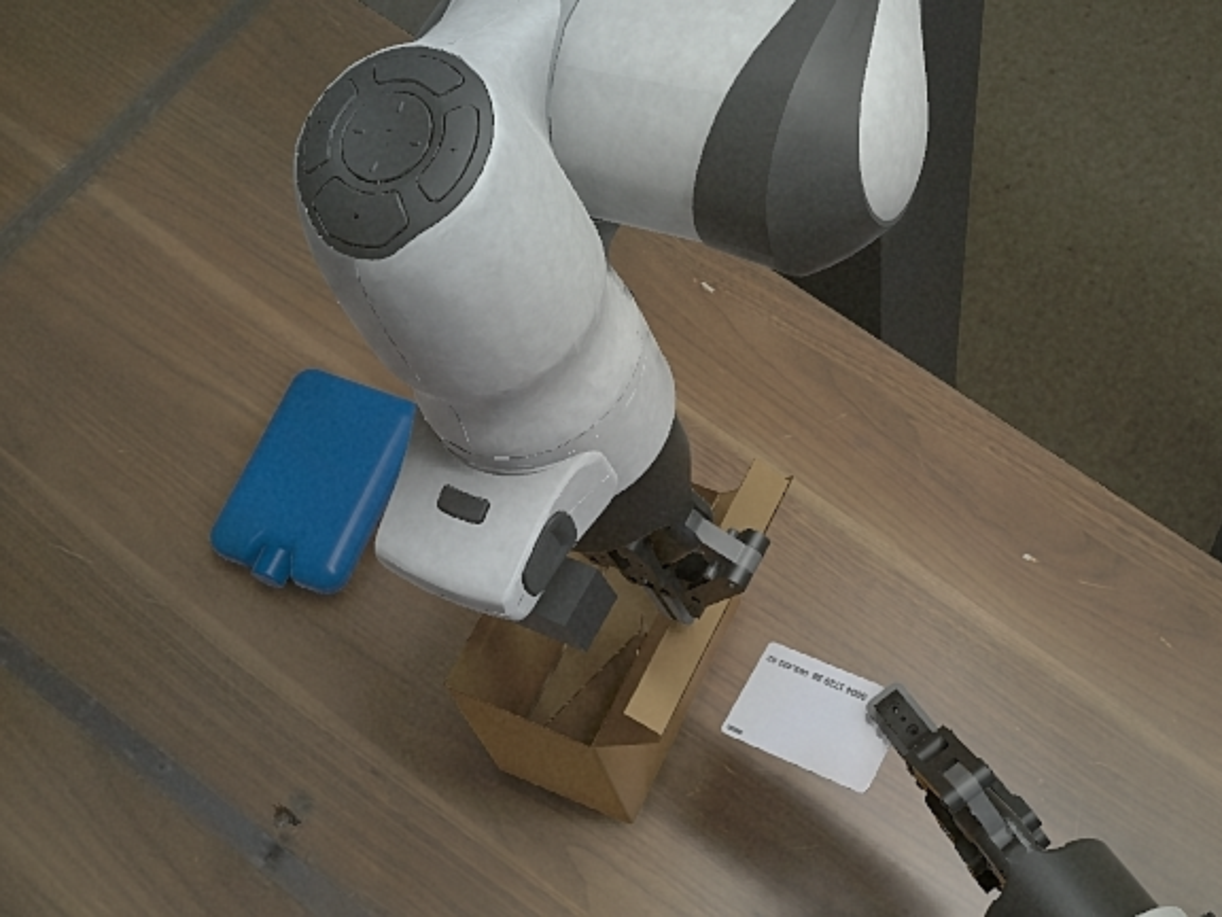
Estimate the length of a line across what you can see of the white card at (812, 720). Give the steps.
True size ~ 5.3 cm
Endpoints: (794, 763), (835, 668)
Apparent size = sqrt((835 - 794)**2 + (763 - 668)**2) = 103 px
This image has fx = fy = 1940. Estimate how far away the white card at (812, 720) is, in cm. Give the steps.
Distance from the camera = focal length * true size / apparent size = 1940 * 5.3 / 103 = 99.8 cm
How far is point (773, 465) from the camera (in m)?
1.200
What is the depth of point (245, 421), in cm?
122.4
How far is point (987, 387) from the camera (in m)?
2.185
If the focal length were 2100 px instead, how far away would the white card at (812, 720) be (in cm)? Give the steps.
Distance from the camera = focal length * true size / apparent size = 2100 * 5.3 / 103 = 108.1 cm
